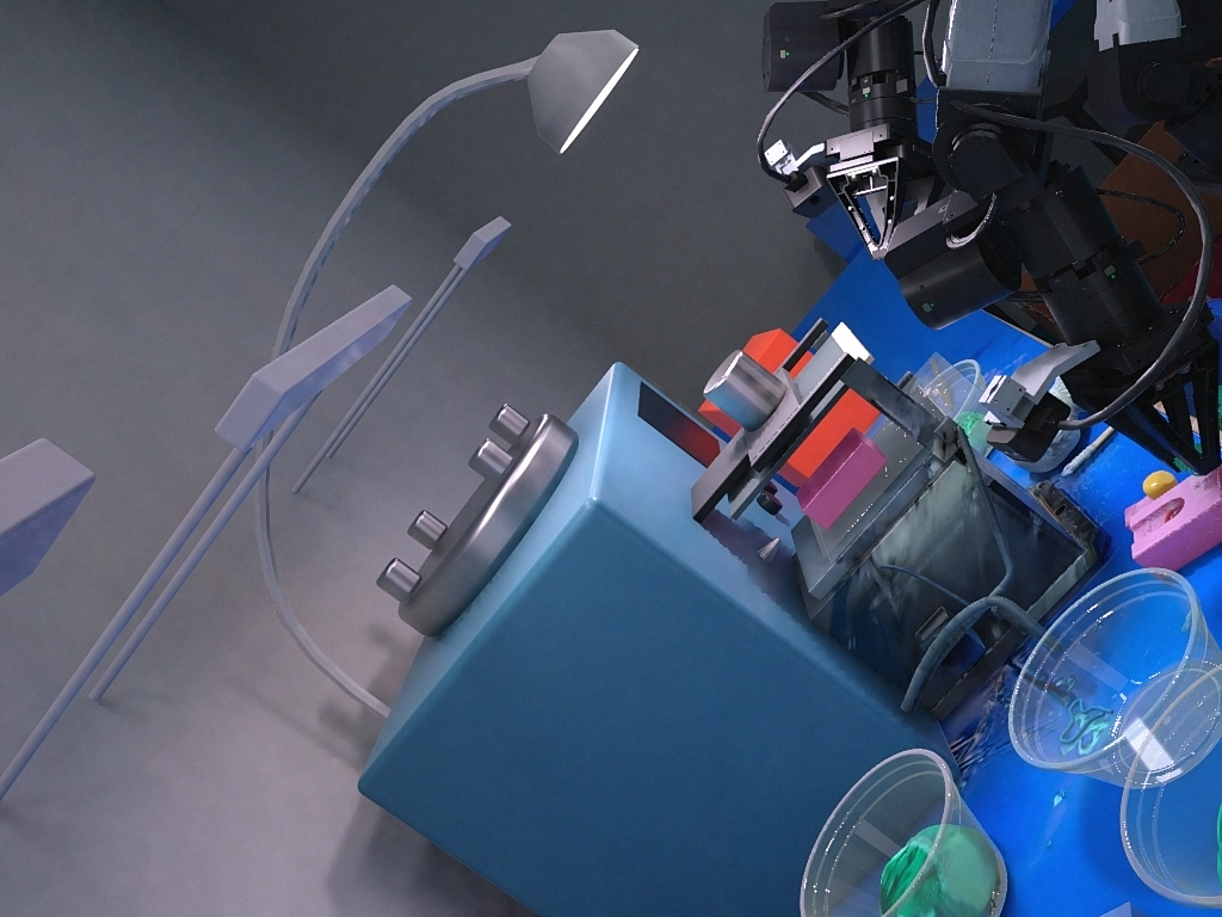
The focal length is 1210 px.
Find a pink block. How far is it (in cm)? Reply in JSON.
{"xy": [828, 497], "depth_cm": 91.6}
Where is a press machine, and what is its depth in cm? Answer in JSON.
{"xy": [938, 566], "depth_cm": 88.1}
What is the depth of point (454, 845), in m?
0.87
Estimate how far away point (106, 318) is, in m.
1.37
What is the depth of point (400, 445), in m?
1.65
